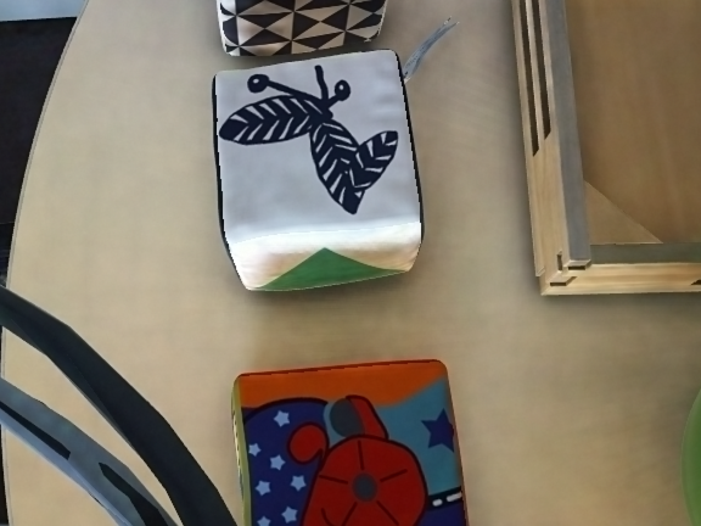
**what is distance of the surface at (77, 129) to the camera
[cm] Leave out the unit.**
44.9

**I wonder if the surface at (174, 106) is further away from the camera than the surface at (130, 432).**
yes

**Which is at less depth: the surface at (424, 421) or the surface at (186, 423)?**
surface at (424, 421)

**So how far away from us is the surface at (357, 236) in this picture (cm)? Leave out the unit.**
36.6

